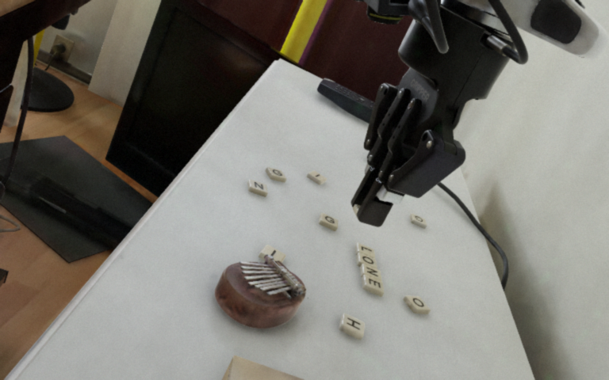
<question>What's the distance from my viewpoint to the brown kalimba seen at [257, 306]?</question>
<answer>Somewhere near 17.1 in.</answer>
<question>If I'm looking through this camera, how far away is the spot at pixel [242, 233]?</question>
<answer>Somewhere near 21.7 in.</answer>
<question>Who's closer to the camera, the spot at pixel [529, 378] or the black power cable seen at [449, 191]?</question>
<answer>The spot at pixel [529, 378], by the look of it.</answer>
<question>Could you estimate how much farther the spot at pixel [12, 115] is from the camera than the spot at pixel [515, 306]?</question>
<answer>Just about 37.7 in.</answer>
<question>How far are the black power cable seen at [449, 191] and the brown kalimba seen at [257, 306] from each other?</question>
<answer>Best guess: 19.9 in.</answer>
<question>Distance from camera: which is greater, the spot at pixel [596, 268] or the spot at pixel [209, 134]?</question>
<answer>My answer is the spot at pixel [209, 134].</answer>
